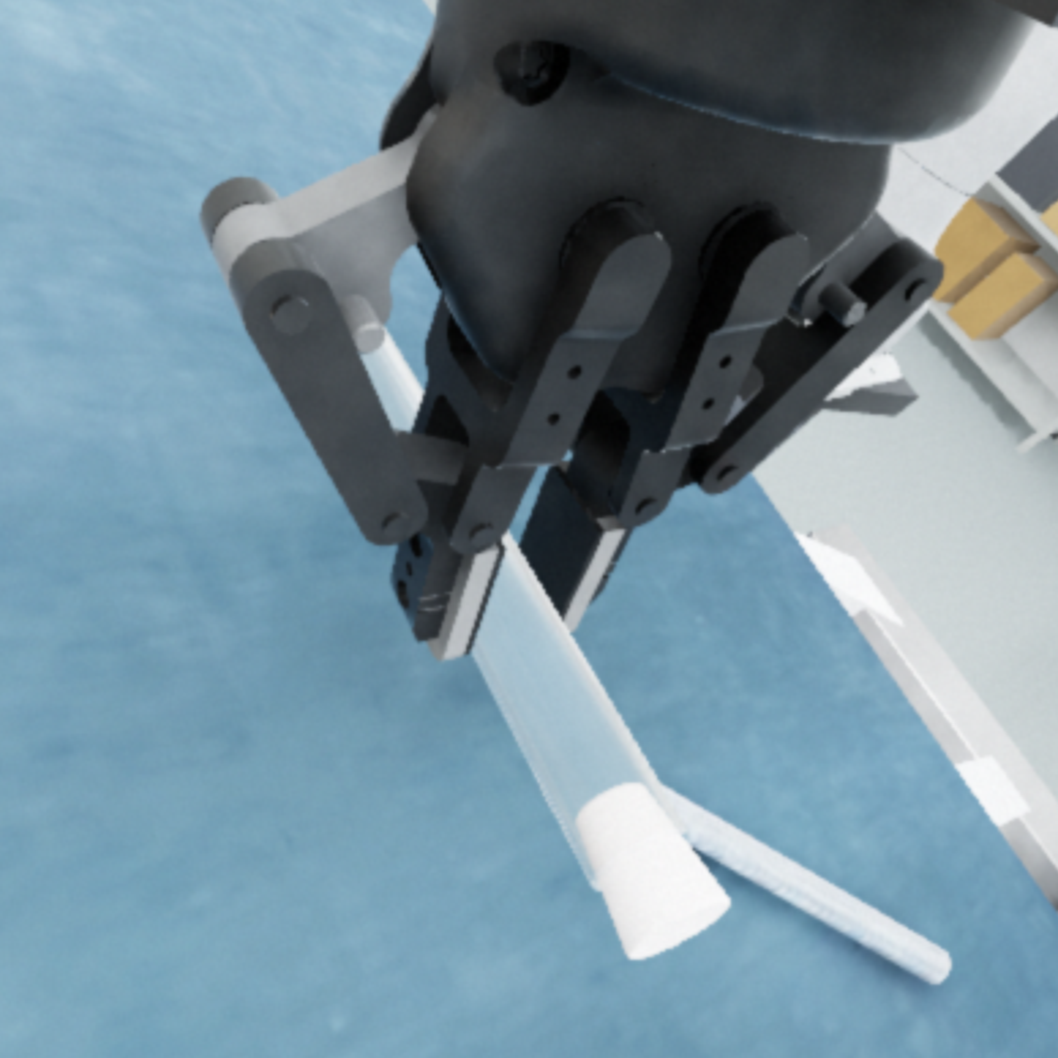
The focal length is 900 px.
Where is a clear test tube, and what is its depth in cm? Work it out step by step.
Position in the image: (609, 773)
Edges: (515, 736), (602, 684)
Span in the image = √((602 - 515)² + (736 - 684)²) = 101 px
Physical span ≈ 2.0 cm
Depth = focal length · physical span / span in the image = 900 · 2.0 / 101 = 17.8 cm
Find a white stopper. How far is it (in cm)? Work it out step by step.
Position in the image: (658, 884)
Edges: (613, 918), (708, 871)
Span in the image = √((708 - 613)² + (918 - 871)²) = 106 px
Physical span ≈ 1.9 cm
Depth = focal length · physical span / span in the image = 900 · 1.9 / 106 = 16.1 cm
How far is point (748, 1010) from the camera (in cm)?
31.0
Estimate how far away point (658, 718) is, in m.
0.372
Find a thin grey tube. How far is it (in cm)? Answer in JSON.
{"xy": [849, 912], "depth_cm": 34.2}
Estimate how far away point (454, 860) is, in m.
0.286
